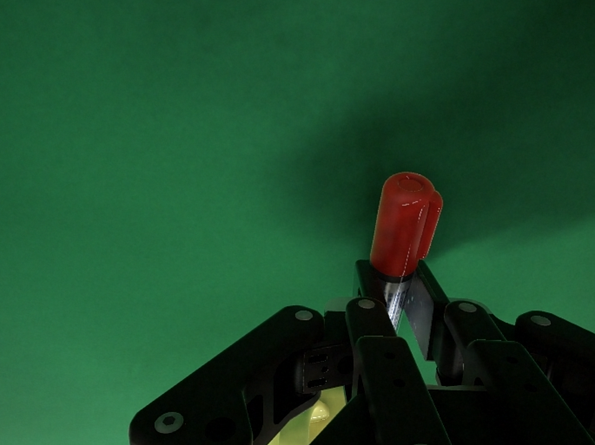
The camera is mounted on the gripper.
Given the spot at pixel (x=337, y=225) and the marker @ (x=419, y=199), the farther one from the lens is the spot at pixel (x=337, y=225).
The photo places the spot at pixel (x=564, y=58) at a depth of 0.127 m.
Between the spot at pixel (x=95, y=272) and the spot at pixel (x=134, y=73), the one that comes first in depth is the spot at pixel (x=134, y=73).
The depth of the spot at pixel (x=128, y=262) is 0.189 m.
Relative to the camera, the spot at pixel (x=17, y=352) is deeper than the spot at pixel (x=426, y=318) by 0.100 m.
